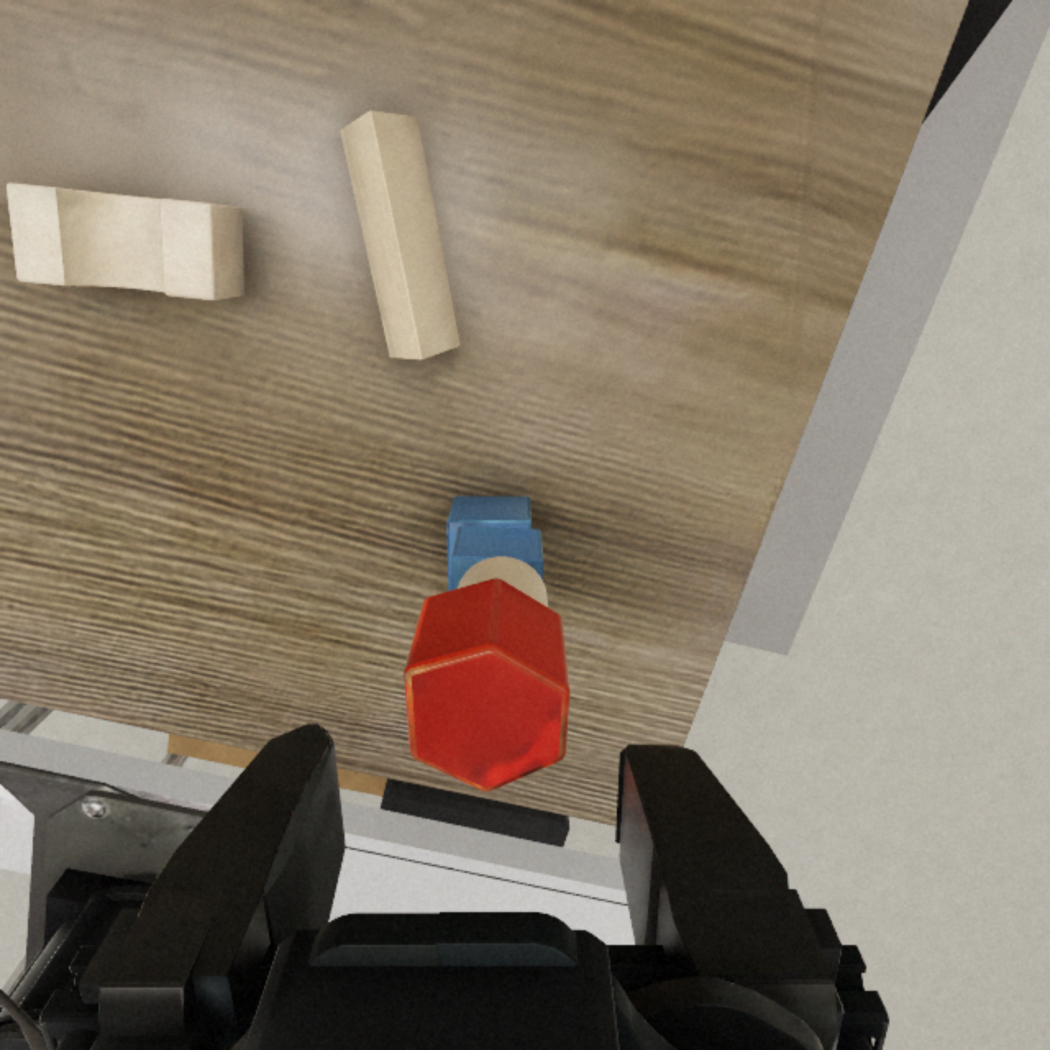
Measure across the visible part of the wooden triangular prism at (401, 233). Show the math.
True span ≈ 2.5 cm
Edge pixels: (364, 241), (437, 227)
Span in pixels = √((437 − 364)² + (241 − 227)²) = 74 px
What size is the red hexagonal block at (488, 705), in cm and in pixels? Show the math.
True span ≈ 5.3 cm
Edge pixels: (478, 582), (495, 789)
Span in pixels = √((495 − 478)² + (789 − 582)²) = 208 px
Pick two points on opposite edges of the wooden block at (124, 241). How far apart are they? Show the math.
True span ≈ 2.9 cm
Edge pixels: (120, 286), (129, 195)
Span in pixels = √((129 − 120)² + (286 − 195)²) = 91 px
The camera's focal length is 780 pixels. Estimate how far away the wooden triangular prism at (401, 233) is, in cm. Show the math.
Depth = focal length × true span / span in pixels = 780 × 2.5 / 74 = 26.4 cm
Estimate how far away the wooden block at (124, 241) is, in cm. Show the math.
Depth = focal length × true span / span in pixels = 780 × 2.9 / 91 = 24.9 cm
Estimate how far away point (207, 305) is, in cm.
27.4
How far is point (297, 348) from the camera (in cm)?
27.9
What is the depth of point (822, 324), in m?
0.277
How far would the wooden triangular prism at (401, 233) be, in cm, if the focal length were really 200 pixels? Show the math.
Depth = focal length × true span / span in pixels = 200 × 2.5 / 74 = 6.8 cm
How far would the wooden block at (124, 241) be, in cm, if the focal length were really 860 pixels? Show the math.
Depth = focal length × true span / span in pixels = 860 × 2.9 / 91 = 27.4 cm
